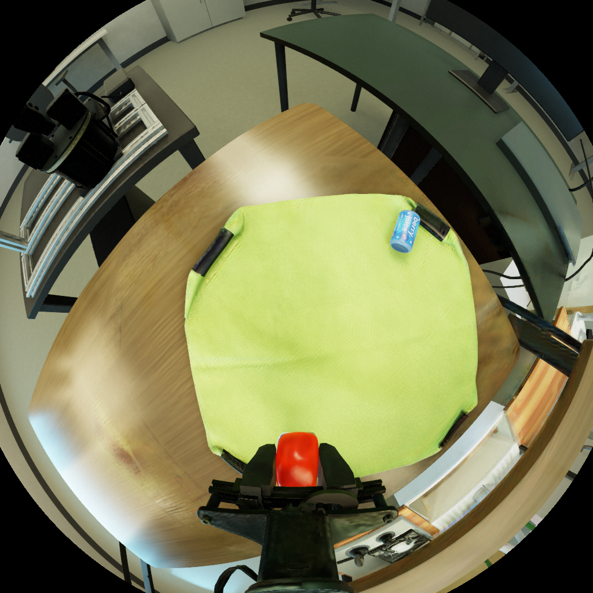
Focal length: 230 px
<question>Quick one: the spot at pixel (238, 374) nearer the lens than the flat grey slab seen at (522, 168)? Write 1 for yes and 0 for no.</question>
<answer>1</answer>
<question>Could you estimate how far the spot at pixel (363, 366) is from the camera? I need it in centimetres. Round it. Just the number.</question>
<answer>19</answer>
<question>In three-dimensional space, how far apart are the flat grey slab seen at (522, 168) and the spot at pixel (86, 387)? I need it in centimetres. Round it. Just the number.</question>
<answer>90</answer>
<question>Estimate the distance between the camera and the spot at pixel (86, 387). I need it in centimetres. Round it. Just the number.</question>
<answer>19</answer>
